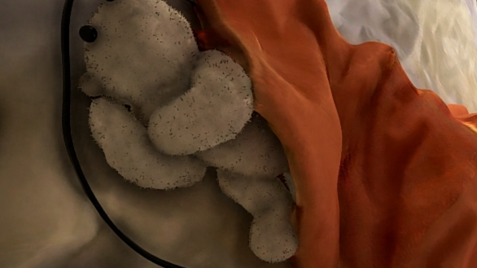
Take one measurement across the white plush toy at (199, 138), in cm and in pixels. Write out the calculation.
Actual size ≈ 16.4 cm
Opposite edges: (78, 30), (291, 219)
Size in pixels = √((291 − 78)² + (219 − 30)²) = 285 px
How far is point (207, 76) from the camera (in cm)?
18.2
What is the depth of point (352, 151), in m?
0.335
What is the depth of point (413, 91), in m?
0.371
